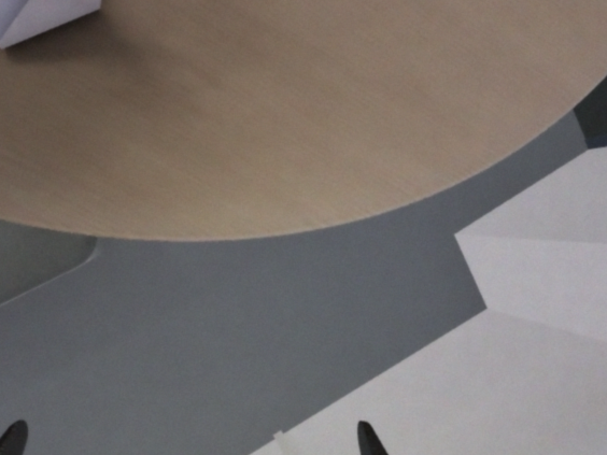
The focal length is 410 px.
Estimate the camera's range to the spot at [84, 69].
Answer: 203 millimetres.
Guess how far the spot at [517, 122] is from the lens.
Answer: 299 millimetres.
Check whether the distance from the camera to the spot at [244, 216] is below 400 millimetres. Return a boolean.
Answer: True
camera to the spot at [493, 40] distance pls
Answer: 291 millimetres.
